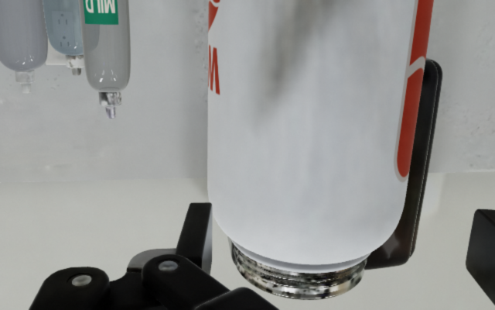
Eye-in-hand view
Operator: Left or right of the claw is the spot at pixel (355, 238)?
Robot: Right for the spot at pixel (355, 238).
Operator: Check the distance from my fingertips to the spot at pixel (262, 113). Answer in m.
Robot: Around 0.045 metres to the spot at pixel (262, 113).
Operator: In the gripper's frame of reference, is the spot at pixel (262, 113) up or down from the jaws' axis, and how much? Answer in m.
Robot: Shift 0.032 metres up.
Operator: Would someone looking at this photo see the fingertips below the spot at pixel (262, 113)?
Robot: Yes.
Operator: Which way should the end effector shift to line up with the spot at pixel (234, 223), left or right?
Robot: It's left for the spot at pixel (234, 223).
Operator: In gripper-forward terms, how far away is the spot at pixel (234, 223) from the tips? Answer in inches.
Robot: Estimated 1.0 inches.
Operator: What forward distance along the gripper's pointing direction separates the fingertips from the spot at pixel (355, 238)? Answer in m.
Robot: The spot at pixel (355, 238) is 0.016 metres ahead.
